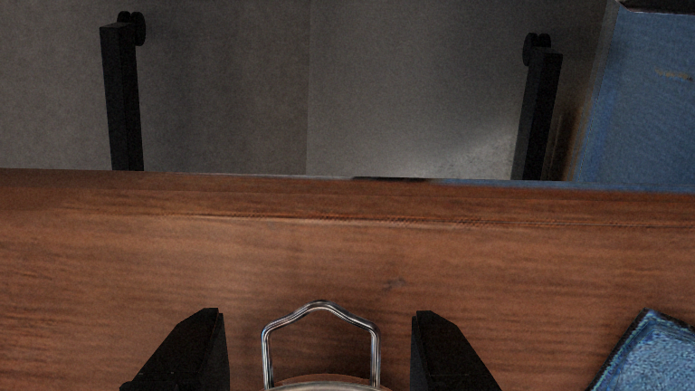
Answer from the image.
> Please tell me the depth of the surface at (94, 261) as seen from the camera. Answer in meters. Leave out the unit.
0.203
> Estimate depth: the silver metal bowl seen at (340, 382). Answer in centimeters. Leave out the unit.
18.4
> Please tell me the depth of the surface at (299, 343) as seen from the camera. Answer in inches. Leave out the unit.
8.4
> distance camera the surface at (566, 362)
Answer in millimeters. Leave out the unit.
217
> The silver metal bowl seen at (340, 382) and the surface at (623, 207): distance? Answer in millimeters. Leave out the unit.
105
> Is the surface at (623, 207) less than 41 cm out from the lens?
Yes.
